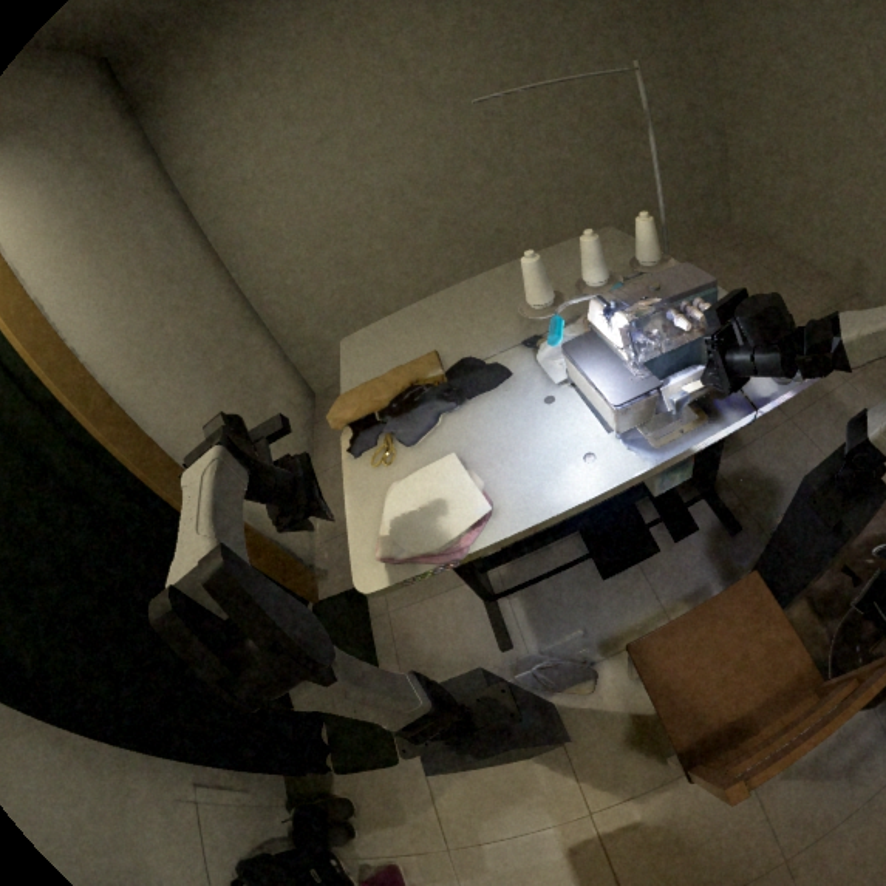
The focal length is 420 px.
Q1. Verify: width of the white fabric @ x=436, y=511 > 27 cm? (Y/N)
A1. N

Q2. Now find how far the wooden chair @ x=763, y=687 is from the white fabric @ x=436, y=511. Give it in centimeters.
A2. 76.7 cm

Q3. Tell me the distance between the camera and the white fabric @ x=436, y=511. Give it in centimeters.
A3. 76.1 cm

